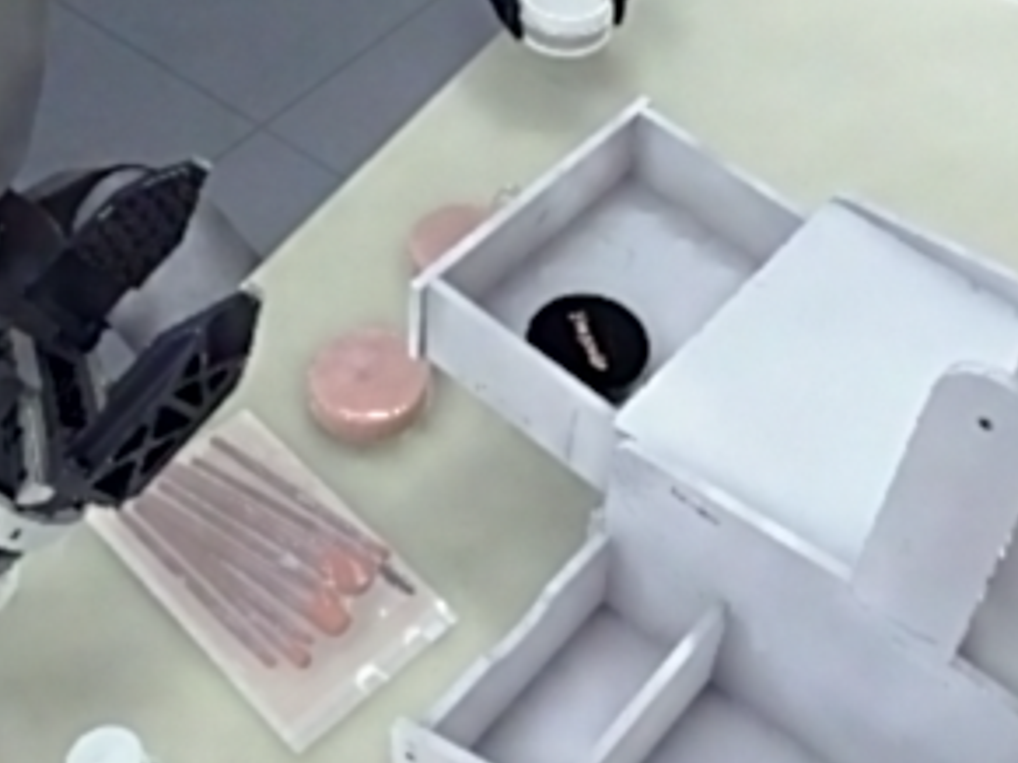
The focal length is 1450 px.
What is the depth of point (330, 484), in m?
0.641
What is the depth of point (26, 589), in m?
0.597
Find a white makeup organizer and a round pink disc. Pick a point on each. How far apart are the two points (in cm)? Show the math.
White makeup organizer: pixel (774, 680), depth ≈ 55.3 cm
Round pink disc: pixel (365, 379), depth ≈ 65.8 cm
Difference in the image plane ≈ 20.4 cm
Depth difference = 65.8 - 55.3 = 10.5 cm
Distance = √(difference in the image plane² + depth difference²) = √(20.4² + 10.5²) = 22.9 cm
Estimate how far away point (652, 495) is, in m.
0.529
